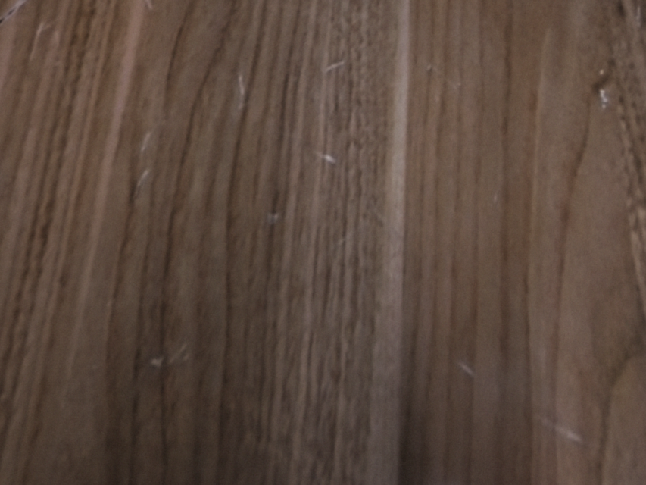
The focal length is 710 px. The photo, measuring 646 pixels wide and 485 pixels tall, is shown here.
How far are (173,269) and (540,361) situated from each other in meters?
0.125

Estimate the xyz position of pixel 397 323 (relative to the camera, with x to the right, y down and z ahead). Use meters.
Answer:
(0.025, 0.027, 0.232)

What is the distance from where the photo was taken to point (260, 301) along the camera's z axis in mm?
237

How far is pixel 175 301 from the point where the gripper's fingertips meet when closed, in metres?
0.175

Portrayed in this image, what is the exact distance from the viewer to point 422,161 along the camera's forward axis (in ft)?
0.837

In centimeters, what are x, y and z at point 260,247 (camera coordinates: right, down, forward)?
(-2.2, 0.2, 24.4)

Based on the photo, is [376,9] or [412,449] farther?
[376,9]

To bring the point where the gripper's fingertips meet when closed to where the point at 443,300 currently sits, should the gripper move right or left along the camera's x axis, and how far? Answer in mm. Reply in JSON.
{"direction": "right", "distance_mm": 39}

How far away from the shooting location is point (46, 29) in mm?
283

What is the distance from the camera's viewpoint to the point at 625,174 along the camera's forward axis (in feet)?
0.823

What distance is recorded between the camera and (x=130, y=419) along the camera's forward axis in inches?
8.78

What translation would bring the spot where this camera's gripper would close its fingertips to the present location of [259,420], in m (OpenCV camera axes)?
(-0.021, 0.049, 0.151)

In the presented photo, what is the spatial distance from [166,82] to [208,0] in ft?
0.138

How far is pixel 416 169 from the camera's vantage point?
0.833 feet

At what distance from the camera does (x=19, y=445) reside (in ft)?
0.725

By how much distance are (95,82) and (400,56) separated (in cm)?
11.8

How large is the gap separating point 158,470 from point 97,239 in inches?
3.24

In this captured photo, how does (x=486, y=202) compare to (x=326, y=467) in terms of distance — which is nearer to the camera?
(x=326, y=467)

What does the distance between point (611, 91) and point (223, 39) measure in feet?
0.493

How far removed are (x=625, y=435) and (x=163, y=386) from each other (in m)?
0.145

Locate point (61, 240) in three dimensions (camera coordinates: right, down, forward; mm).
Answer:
(-91, -1, 247)

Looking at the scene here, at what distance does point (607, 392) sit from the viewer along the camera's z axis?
22.2cm

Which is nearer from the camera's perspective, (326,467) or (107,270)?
(326,467)

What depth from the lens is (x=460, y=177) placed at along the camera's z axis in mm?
252

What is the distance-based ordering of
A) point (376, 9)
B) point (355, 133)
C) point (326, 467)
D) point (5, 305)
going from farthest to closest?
point (376, 9), point (355, 133), point (5, 305), point (326, 467)

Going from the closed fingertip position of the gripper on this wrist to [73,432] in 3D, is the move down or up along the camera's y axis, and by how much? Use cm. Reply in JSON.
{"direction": "down", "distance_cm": 5.3}

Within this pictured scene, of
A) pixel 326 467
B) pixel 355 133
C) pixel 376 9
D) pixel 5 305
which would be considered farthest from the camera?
pixel 376 9
